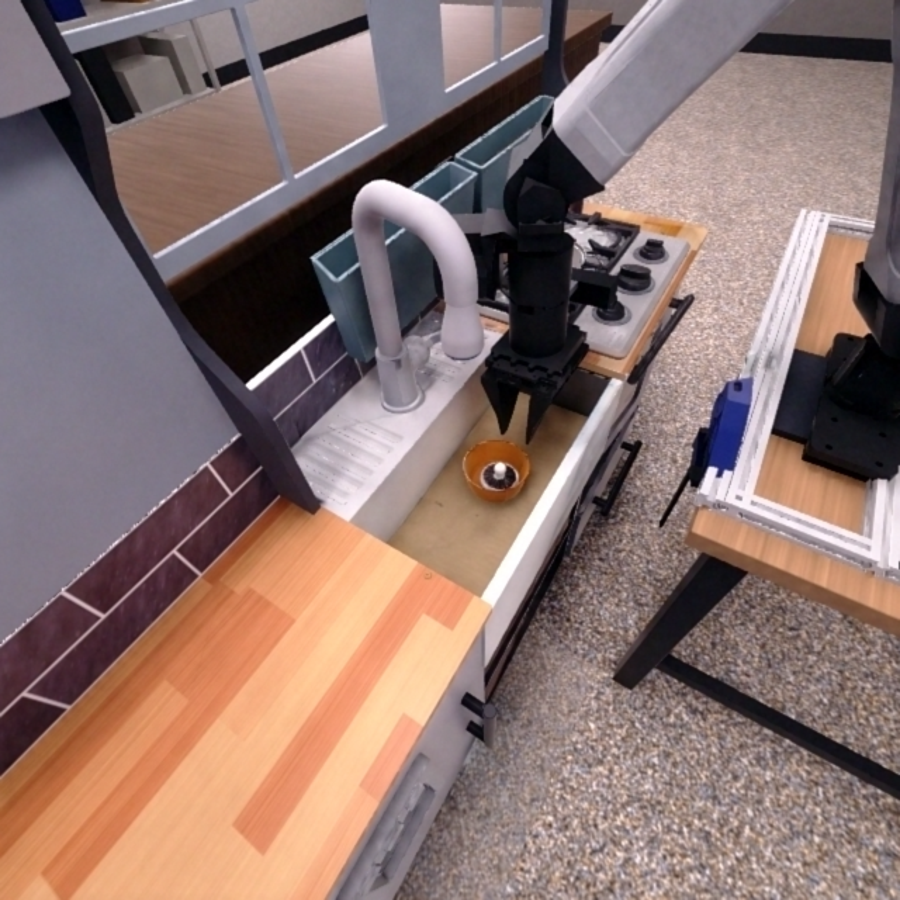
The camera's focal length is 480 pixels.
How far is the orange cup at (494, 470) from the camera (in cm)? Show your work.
Real size ~ 8.0 cm
Opposite edges: (473, 492), (518, 447)
Apparent size = sqrt((518 - 473)**2 + (492 - 447)**2) = 64 px
Distance from the camera = focal length * real size / apparent size = 480 * 8.0 / 64 = 60.0 cm
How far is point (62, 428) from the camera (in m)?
0.291
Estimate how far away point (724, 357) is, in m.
1.336
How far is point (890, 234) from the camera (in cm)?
35.9
